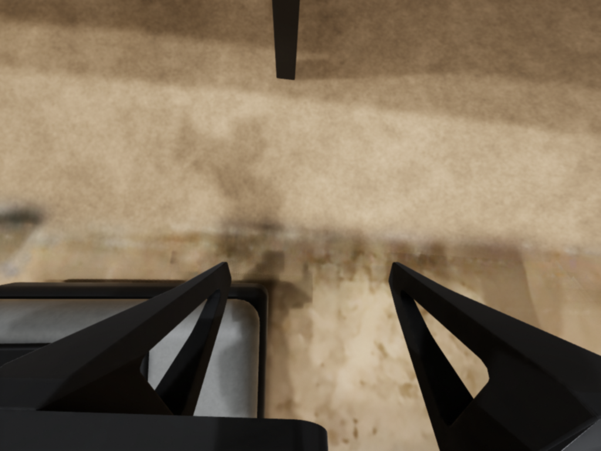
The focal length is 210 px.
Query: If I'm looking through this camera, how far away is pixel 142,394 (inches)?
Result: roughly 2.4 in
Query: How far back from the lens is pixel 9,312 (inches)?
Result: roughly 11.1 in
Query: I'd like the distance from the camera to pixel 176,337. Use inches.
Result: roughly 11.0 in
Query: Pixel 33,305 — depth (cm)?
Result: roughly 29.6 cm
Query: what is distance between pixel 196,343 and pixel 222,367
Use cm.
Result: roughly 24.2 cm
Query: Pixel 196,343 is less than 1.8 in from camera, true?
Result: nope
